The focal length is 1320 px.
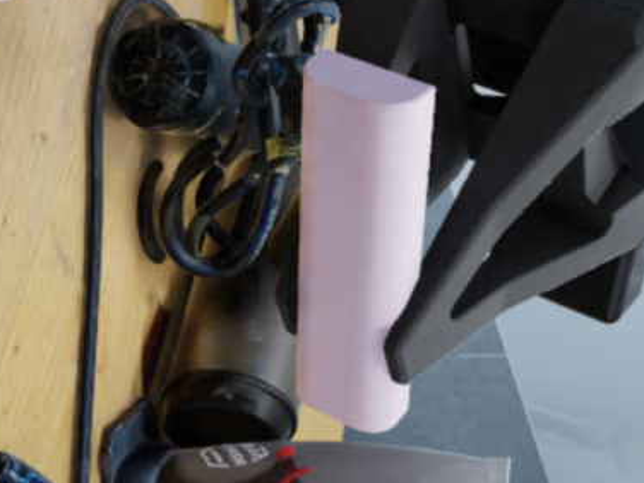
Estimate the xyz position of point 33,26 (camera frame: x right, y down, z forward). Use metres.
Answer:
(-0.102, -0.077, 0.474)

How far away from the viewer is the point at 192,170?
0.546 metres

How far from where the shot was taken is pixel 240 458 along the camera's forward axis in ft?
1.701

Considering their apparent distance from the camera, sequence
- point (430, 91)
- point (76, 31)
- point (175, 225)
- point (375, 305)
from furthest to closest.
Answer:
point (175, 225)
point (76, 31)
point (375, 305)
point (430, 91)

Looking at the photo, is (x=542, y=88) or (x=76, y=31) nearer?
(x=542, y=88)

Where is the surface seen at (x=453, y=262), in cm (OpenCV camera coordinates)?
(2.5, 0.4, 24.8)

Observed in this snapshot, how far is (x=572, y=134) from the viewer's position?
24.9 centimetres

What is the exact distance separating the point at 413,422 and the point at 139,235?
40.46 inches

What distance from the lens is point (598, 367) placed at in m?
1.367

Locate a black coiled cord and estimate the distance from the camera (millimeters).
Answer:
[189,257], 548 millimeters

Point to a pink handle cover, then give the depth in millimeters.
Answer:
(382, 155), 225 millimeters

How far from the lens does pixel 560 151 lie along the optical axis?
0.821 ft

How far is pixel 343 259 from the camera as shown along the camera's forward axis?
24.2 centimetres

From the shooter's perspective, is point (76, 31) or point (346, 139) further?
point (76, 31)

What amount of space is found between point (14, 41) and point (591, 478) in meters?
1.306

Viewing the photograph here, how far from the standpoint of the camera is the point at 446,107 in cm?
29.8

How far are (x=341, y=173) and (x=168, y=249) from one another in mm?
323

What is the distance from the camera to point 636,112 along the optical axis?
10.45 inches

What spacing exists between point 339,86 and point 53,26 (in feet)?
0.949
